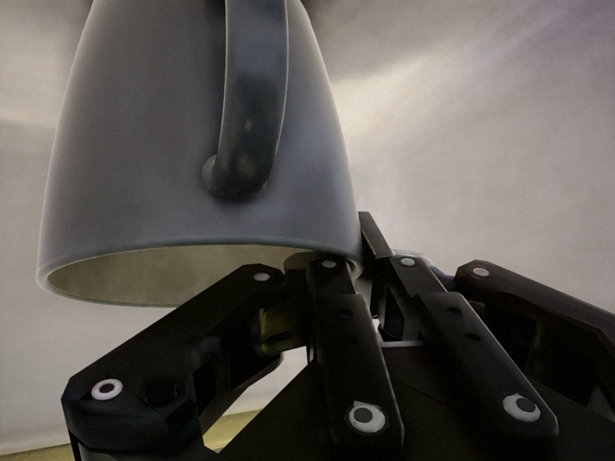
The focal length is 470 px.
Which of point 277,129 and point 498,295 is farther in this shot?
point 498,295

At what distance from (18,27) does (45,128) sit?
0.05 m

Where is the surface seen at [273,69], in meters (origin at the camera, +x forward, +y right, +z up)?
(0.089, -0.006, 0.030)

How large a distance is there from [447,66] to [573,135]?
62 millimetres

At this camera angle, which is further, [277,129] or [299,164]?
[299,164]

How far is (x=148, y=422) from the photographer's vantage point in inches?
3.08

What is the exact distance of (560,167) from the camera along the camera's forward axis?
0.19 meters

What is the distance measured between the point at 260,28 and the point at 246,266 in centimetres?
6.1

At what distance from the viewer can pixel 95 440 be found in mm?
81

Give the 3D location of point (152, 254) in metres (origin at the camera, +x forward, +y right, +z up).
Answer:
(0.191, -0.062, -0.010)

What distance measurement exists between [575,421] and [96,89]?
13.2cm

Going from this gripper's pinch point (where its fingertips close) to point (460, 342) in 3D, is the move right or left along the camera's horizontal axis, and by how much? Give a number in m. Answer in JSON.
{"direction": "right", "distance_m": 0.017}

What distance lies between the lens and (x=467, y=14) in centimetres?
18.5

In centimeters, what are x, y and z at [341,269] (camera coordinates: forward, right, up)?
(12.5, 0.9, -1.0)

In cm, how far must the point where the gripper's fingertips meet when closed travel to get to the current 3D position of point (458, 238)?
8.6

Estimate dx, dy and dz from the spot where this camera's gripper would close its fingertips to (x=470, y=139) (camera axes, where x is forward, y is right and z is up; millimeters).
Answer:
(51, 66, 46)

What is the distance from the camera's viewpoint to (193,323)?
0.332 feet

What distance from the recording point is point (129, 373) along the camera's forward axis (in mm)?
87

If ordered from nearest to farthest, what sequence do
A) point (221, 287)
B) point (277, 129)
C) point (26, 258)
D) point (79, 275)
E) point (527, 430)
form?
point (527, 430) < point (277, 129) < point (221, 287) < point (79, 275) < point (26, 258)

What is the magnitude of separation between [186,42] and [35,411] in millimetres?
185

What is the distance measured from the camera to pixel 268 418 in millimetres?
84

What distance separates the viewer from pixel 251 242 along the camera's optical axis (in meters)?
0.11

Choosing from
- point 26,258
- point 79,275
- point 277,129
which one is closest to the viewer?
point 277,129

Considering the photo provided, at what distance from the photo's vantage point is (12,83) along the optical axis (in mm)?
194

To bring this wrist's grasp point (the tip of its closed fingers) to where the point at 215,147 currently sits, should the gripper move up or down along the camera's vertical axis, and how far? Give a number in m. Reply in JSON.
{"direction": "up", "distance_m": 0.023}

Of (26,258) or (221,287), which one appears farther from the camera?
(26,258)
